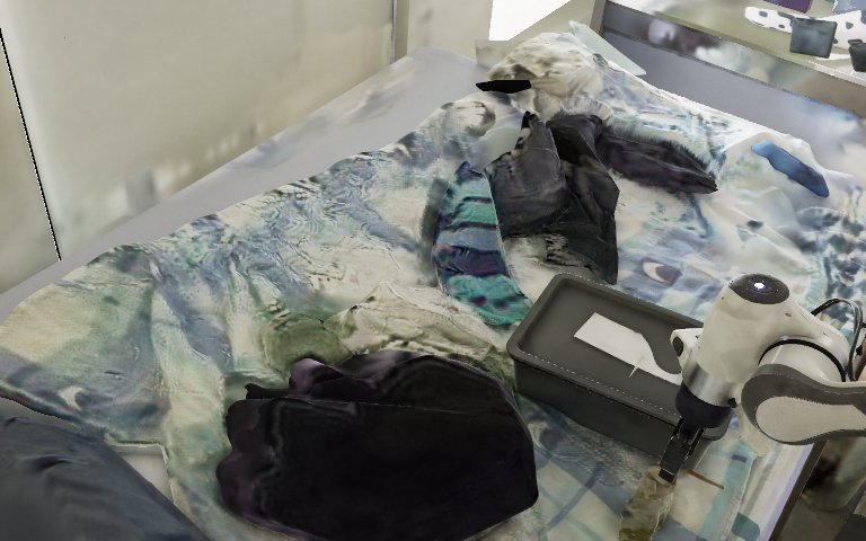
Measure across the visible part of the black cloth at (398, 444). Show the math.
Actual span ≈ 47.1 cm
Opposite edges: (231, 444), (533, 444)
Span in pixels = 533 − 231 = 302 px
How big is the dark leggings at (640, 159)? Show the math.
Actual span ≈ 27.6 cm
Opposite edges: (595, 148), (712, 178)
Span in pixels = √((712 − 595)² + (178 − 148)²) = 121 px
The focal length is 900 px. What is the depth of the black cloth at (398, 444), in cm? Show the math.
Distance = focal length × actual span ÷ span in pixels = 900 × 47.1 ÷ 302 = 140.4 cm
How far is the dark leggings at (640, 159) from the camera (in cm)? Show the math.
Distance = focal length × actual span ÷ span in pixels = 900 × 27.6 ÷ 121 = 205.3 cm
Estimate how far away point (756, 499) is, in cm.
141.9
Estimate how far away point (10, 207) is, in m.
1.724
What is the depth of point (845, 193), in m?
2.103
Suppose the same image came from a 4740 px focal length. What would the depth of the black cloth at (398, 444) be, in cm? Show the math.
Distance = focal length × actual span ÷ span in pixels = 4740 × 47.1 ÷ 302 = 739.3 cm
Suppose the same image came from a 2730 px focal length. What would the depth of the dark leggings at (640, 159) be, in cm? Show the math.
Distance = focal length × actual span ÷ span in pixels = 2730 × 27.6 ÷ 121 = 622.7 cm
